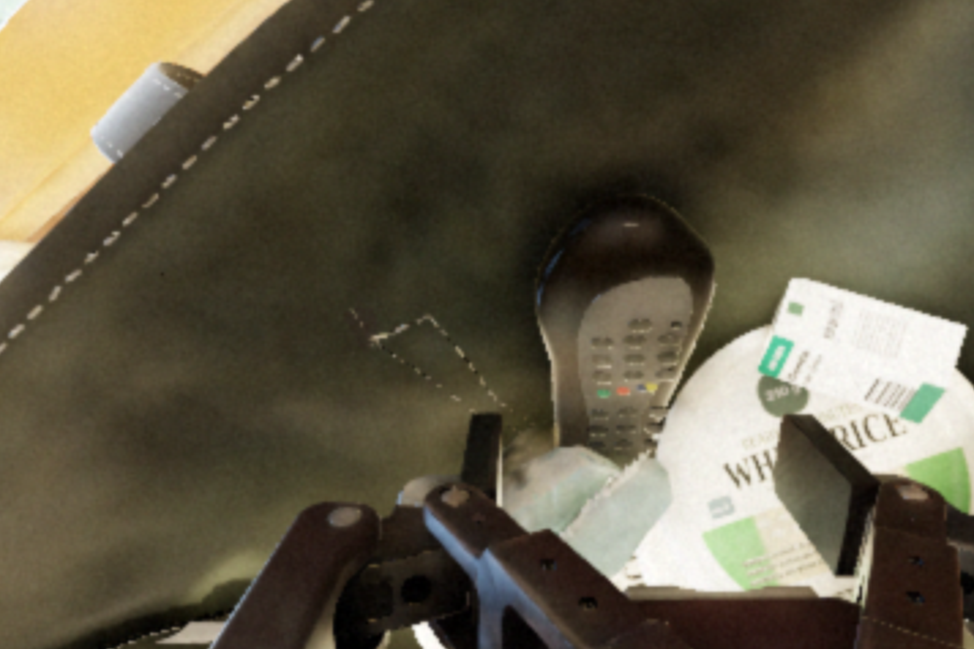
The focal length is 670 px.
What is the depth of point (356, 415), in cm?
22.0
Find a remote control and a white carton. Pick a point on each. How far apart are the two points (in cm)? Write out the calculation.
Remote control: pixel (596, 312), depth ≈ 23.0 cm
White carton: pixel (819, 355), depth ≈ 26.2 cm
Offset in the image plane ≈ 9.1 cm
Depth offset = 26.2 - 23.0 = 3.2 cm
Total distance = √(offset in the image plane² + depth offset²) = √(9.1² + 3.2²) = 9.6 cm
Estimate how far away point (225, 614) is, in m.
0.247
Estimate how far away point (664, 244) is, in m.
0.206
